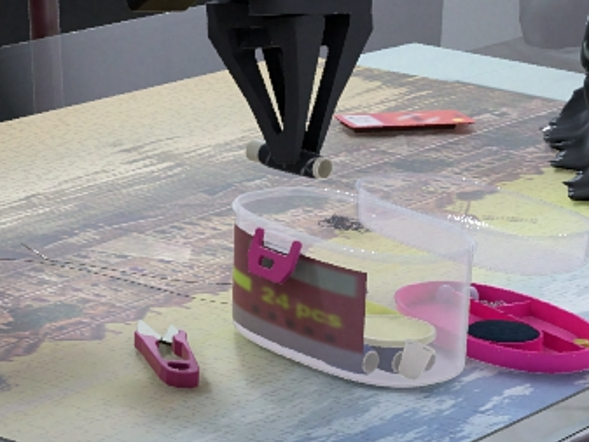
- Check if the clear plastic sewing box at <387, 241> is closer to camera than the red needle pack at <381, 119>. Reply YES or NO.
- YES.
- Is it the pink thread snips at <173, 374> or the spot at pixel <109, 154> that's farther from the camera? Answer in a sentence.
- Looking at the pink thread snips at <173, 374> and the spot at pixel <109, 154>, the one further back is the spot at pixel <109, 154>.
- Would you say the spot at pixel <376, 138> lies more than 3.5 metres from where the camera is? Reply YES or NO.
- NO.
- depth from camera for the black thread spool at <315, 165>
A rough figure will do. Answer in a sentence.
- The range from the camera to the black thread spool at <315, 165> is 1.4 metres.
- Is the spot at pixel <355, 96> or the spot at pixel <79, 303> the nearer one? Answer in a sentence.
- Of the spot at pixel <355, 96> and the spot at pixel <79, 303>, the shallower in depth is the spot at pixel <79, 303>.
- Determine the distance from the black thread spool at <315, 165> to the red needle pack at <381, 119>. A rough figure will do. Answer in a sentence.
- The segment joining the black thread spool at <315, 165> and the red needle pack at <381, 119> has a length of 0.5 metres.
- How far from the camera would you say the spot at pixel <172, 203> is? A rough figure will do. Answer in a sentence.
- Along the camera's viewing axis, the spot at pixel <172, 203> is 1.7 metres out.
